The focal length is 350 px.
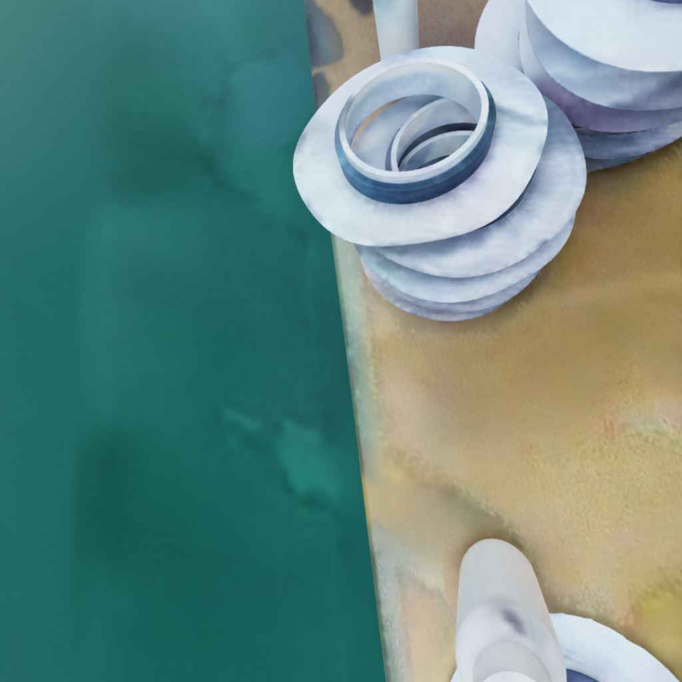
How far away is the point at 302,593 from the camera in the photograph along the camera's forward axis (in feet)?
0.71

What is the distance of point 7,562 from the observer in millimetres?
263

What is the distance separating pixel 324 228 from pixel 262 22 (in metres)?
0.25

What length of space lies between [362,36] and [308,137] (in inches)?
7.16

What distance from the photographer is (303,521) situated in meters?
0.23

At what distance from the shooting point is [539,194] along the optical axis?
158 mm

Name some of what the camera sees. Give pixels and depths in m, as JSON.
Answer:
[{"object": "white glue bottle", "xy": [519, 611], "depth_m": 0.119}]

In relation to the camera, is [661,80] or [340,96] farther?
[340,96]

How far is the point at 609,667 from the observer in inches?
6.12

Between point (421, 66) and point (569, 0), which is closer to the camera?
point (569, 0)

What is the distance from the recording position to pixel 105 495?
10.22 inches

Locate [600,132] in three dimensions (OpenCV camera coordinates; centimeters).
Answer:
(13.5, -10.8, 18.4)

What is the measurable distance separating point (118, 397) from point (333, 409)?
0.569 feet

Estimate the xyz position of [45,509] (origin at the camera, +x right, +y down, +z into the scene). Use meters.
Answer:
(-0.223, 0.127, 0.267)

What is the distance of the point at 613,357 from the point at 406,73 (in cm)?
17.7

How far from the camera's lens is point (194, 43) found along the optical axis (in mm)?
365

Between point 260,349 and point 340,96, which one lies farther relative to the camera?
point 260,349

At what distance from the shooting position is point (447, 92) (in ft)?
0.54
